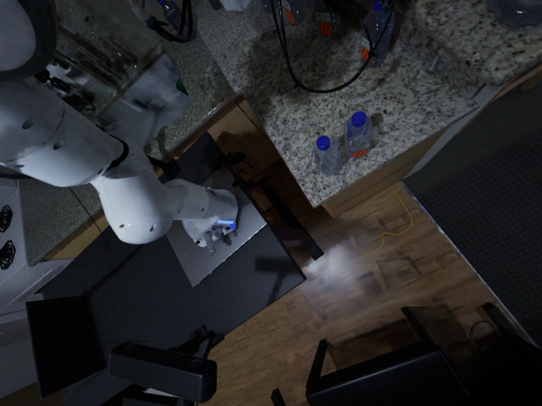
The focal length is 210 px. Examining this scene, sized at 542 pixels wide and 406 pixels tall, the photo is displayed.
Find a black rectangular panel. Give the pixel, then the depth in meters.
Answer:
(73, 345), 0.818 meters

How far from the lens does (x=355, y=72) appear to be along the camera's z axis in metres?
0.660

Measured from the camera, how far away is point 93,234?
4.127ft

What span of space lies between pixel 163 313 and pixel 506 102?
2.060 meters

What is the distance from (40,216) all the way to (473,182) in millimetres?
2466

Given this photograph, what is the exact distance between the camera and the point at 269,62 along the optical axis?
2.570ft

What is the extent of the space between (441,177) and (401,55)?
939 mm

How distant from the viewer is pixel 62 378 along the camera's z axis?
73.2 cm

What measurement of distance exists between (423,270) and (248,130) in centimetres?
126.9

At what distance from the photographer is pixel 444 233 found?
47.34 inches

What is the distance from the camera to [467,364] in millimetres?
1087

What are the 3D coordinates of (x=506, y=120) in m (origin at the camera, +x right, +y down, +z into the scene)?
(1.331, -0.466, 1.182)

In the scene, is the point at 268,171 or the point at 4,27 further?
the point at 268,171

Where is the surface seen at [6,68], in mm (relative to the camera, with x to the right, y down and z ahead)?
(-202, -102, 160)

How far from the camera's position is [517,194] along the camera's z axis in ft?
3.671

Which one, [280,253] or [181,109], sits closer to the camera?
[280,253]

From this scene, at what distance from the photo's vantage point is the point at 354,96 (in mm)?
649

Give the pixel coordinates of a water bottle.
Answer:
(360,148)

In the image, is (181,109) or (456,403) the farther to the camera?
(181,109)
